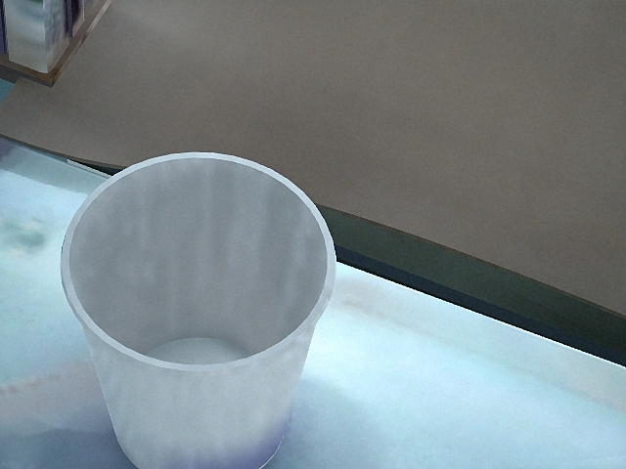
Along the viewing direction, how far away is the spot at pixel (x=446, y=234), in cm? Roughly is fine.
~76 cm

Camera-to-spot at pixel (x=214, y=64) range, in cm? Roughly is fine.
~80 cm

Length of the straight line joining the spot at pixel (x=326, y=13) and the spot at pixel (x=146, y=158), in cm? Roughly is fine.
~9 cm

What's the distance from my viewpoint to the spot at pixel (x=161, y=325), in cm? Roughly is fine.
~73 cm

